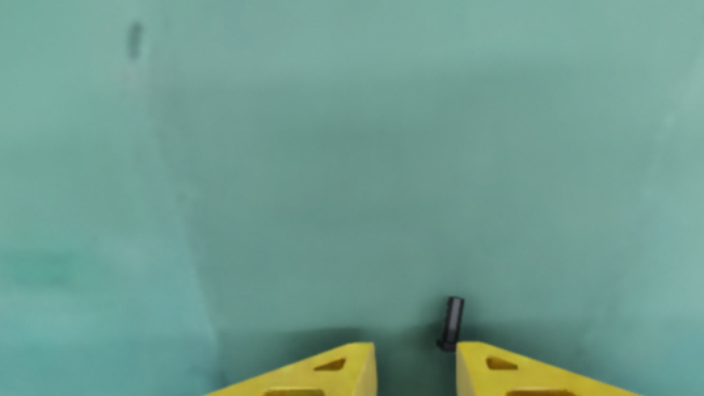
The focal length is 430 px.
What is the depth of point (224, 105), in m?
0.097
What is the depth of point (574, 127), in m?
0.097
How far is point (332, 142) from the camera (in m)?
0.098
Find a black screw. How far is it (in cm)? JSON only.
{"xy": [451, 341], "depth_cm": 9.6}
